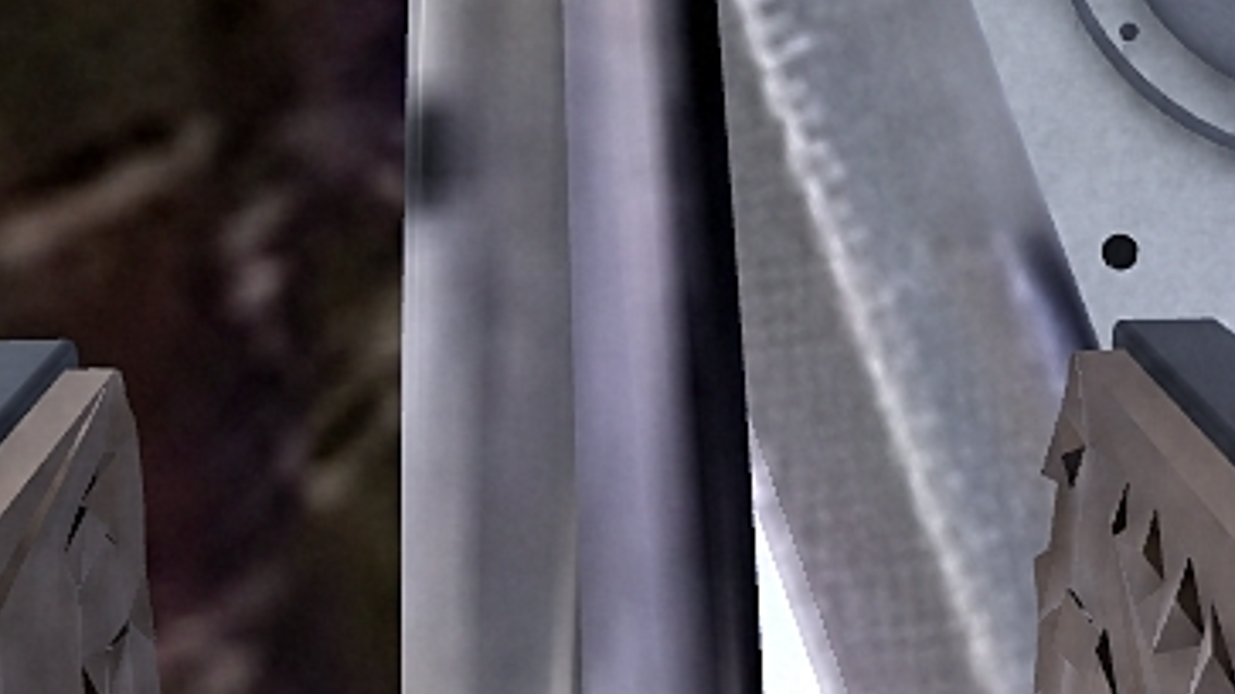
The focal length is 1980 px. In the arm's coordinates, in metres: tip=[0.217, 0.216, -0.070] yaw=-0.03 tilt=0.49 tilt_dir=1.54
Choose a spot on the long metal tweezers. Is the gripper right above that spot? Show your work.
Long metal tweezers: at (607, 573)
Where the gripper would land: (602, 647)
Error right in the image ≈ 0.000 m
Error up in the image ≈ 0.003 m
Image right, in the arm's axes = (cos(yaw), sin(yaw)) = (cos(-0.03), sin(-0.03)) = (1.000, -0.030)
Image up, in the arm's axes = (-sin(yaw), cos(yaw)) = (0.030, 1.000)
Move = error right × image right + error up × image up = 0.000 × (1.000, -0.030) + 0.003 × (0.030, 1.000) = (0.000, 0.003) m
Goal = tip + move = (0.217, 0.216) + (0.000, 0.003) = (0.217, 0.219) m
Length of the move = √(0.000² + 0.003²) = 0.003 m
Lined up (within 0.02 m)? 0.003 < 0.02, so yes
